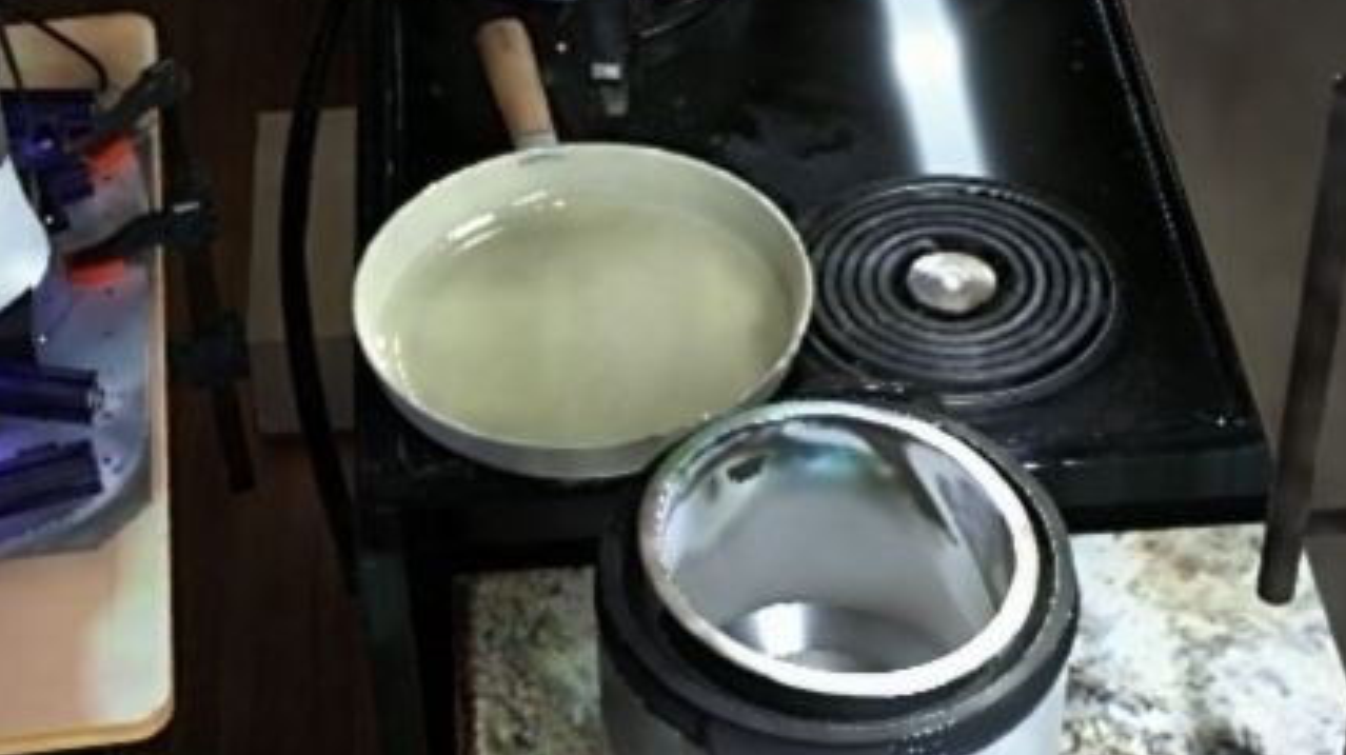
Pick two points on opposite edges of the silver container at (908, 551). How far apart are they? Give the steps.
True size ≈ 20.5 cm
Opposite edges: (641, 562), (1038, 562)
Apparent size = 1038 - 641 = 397 px
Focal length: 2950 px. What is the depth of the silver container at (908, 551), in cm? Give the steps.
Depth = focal length × true size / apparent size = 2950 × 20.5 / 397 = 152.3 cm
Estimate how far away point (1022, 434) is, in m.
1.82
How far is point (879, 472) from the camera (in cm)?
163.1
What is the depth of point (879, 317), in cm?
189.4
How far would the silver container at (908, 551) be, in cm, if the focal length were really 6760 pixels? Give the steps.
Depth = focal length × true size / apparent size = 6760 × 20.5 / 397 = 349.1 cm
